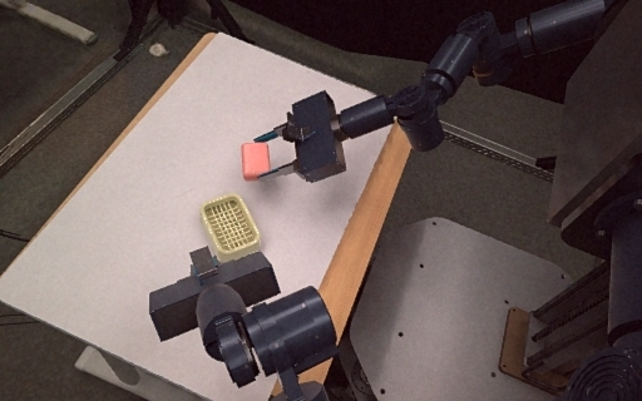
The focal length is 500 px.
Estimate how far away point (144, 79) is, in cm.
202.0
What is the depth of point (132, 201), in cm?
97.3
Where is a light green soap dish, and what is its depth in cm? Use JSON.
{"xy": [212, 236], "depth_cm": 92.2}
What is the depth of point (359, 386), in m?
1.215
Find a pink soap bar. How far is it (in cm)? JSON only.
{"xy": [252, 163], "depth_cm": 96.4}
